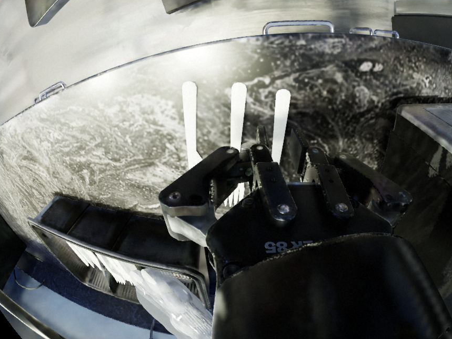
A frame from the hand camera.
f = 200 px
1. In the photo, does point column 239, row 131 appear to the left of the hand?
yep
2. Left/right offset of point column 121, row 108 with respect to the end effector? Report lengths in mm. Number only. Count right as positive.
-150
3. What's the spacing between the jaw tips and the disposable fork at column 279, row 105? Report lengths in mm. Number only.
29
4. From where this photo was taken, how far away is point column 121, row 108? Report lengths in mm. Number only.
174
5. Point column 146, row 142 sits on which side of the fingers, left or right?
left
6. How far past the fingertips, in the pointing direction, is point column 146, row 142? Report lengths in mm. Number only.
16
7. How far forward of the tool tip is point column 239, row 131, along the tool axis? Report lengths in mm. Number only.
11
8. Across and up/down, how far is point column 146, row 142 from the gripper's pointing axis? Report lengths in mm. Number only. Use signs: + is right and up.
-130, -12
